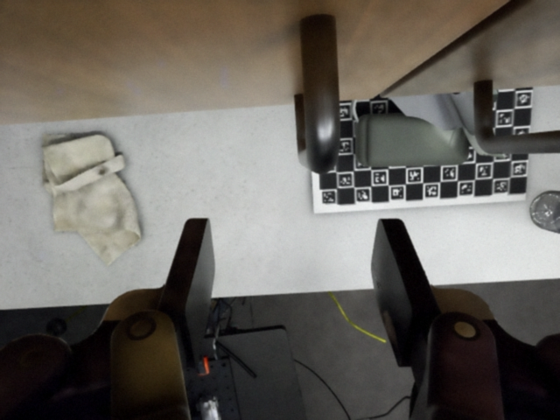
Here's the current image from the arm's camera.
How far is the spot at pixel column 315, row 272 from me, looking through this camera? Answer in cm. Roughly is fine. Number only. 74
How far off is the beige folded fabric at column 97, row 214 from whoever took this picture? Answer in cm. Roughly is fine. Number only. 71
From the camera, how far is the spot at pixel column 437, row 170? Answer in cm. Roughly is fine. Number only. 70
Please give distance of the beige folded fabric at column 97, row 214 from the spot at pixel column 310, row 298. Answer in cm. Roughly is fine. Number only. 110
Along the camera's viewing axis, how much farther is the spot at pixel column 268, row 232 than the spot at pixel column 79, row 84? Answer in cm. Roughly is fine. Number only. 60
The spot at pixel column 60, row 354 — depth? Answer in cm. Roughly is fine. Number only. 7
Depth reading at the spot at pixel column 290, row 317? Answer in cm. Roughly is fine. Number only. 166
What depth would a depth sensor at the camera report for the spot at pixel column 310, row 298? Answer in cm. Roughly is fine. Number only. 165
